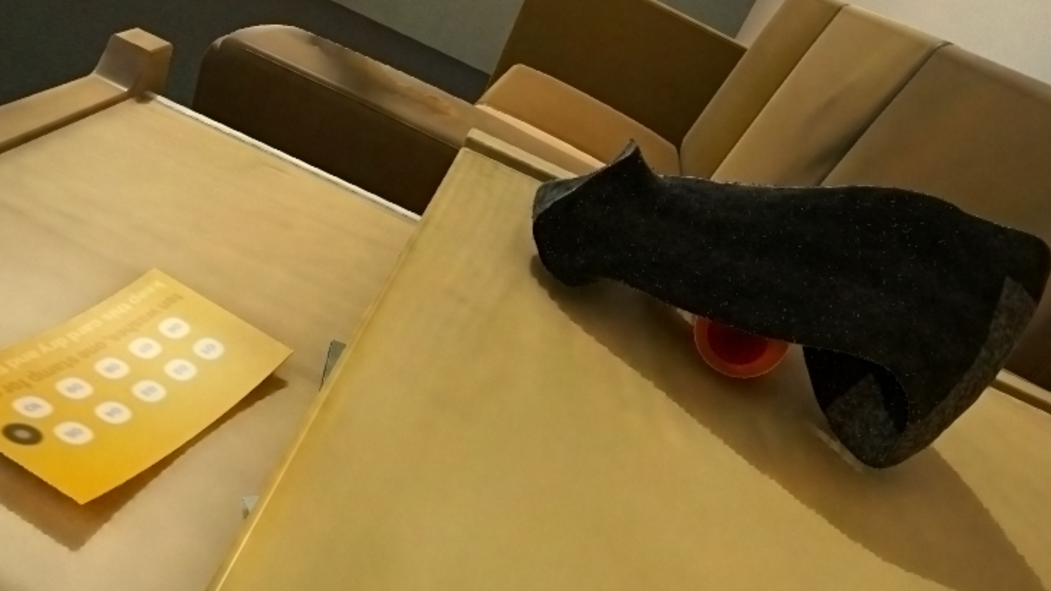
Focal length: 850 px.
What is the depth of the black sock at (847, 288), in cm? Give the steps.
Actual span ≈ 13.4 cm
Edges: (619, 154), (996, 377)
Span in pixels = √((996 − 619)² + (377 − 154)²) = 438 px
Distance = focal length × actual span / span in pixels = 850 × 13.4 / 438 = 26.0 cm
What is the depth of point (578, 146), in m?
1.750
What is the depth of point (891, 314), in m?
0.240
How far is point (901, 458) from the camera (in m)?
0.257
